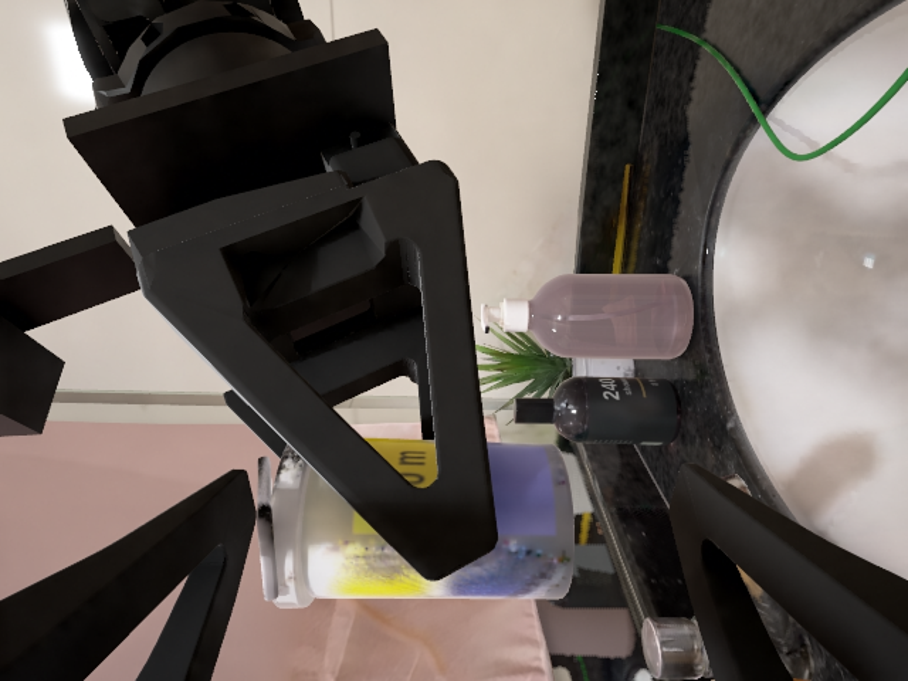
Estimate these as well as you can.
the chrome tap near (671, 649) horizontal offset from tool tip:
Right 117 millimeters.
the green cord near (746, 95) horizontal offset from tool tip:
Right 190 millimeters.
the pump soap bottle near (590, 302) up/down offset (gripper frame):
Down 102 millimeters.
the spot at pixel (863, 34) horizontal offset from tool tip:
Right 211 millimeters.
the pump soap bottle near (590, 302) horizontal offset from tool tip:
Right 106 millimeters.
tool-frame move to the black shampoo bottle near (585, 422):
Right 106 millimeters; down 198 millimeters; forward 285 millimeters.
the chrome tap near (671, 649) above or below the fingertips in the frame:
Below.
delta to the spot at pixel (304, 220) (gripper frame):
Left 32 millimeters; up 52 millimeters; forward 20 millimeters.
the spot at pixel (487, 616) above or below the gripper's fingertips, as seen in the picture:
Below.
